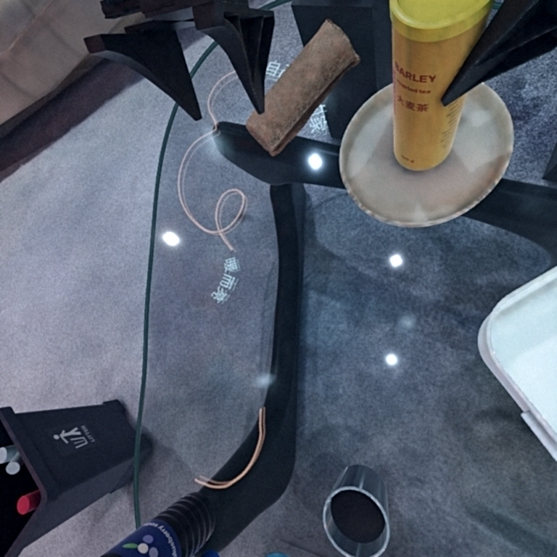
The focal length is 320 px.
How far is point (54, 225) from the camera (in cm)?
120.2
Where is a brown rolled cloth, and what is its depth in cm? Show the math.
Position in the image: (316, 77)
Opposite edges: (283, 72), (320, 104)
Span in pixels = √((320 - 283)² + (104 - 72)²) = 49 px
True span ≈ 6.9 cm
Depth = focal length · true span / span in pixels = 320 · 6.9 / 49 = 45.1 cm
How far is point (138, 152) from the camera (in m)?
1.119
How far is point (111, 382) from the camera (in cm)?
98.7
